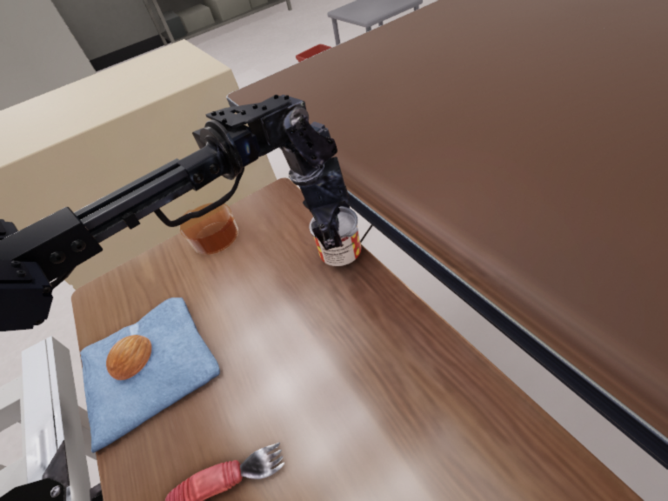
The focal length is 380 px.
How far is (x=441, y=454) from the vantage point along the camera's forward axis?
353 mm

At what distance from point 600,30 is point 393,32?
14.82 inches

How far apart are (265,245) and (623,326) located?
1.471ft

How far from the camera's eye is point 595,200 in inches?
15.26

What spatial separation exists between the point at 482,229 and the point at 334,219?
0.518 ft

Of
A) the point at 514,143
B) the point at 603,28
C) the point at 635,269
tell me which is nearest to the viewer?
the point at 635,269

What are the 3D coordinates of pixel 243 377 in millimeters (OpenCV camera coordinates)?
(-107, 149, 444)

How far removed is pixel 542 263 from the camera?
349mm

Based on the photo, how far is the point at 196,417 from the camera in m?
0.421

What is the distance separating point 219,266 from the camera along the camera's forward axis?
576 mm

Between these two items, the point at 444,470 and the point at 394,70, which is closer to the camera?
the point at 444,470

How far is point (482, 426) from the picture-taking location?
0.362 m

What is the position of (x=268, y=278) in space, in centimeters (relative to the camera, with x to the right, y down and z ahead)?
(-9.4, 4.1, 54.1)

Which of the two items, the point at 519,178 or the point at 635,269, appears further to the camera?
the point at 519,178

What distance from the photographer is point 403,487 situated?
34.1 cm

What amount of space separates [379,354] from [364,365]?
0.073 feet

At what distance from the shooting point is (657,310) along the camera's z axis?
299mm
